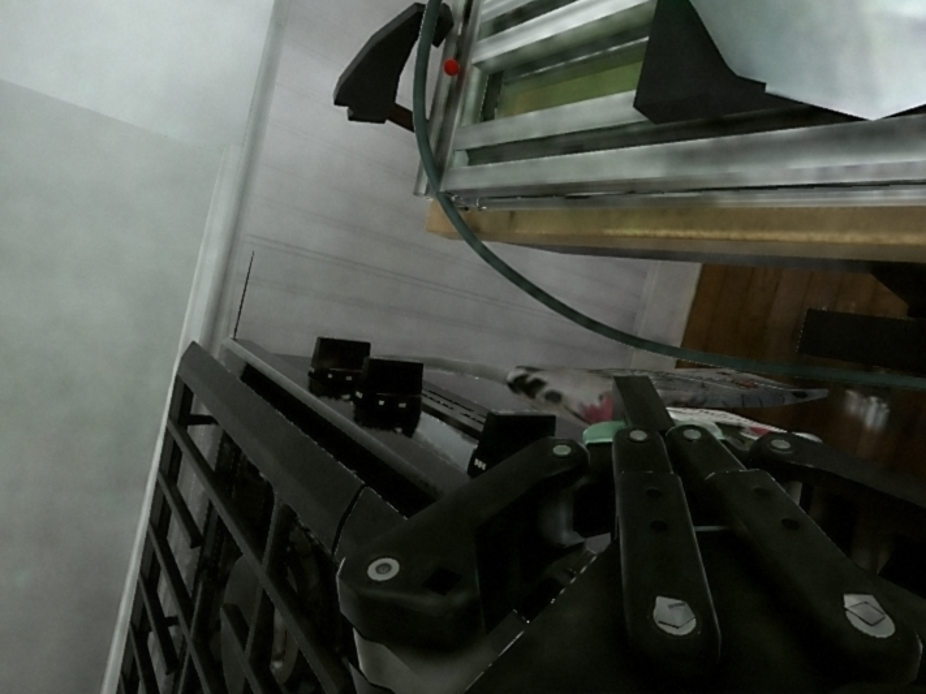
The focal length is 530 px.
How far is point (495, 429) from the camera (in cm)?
29.3
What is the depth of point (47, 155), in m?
0.474
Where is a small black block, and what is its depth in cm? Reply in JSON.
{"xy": [383, 395], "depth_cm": 40.4}
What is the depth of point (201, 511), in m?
0.507
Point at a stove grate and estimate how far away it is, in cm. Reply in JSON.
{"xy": [302, 481], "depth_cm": 27.1}
